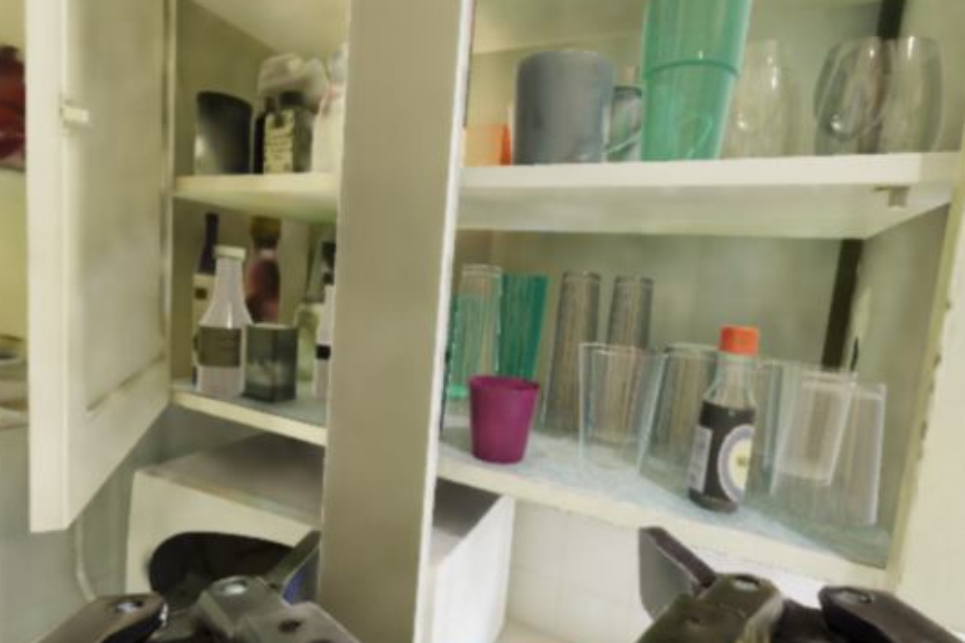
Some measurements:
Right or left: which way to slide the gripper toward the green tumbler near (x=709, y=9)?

Right

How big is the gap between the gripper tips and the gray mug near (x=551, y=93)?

0.415m

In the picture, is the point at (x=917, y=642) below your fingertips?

Yes

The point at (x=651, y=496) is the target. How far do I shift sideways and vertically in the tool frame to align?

Right by 0.159m, down by 0.066m

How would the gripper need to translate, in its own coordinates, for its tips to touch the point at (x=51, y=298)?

Left by 0.298m, up by 0.104m, forward by 0.175m

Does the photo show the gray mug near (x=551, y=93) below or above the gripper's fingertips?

Above

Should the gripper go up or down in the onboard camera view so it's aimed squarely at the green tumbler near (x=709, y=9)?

Up

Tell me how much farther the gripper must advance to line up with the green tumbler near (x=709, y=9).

0.211m

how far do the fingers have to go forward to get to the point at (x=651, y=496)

0.309m

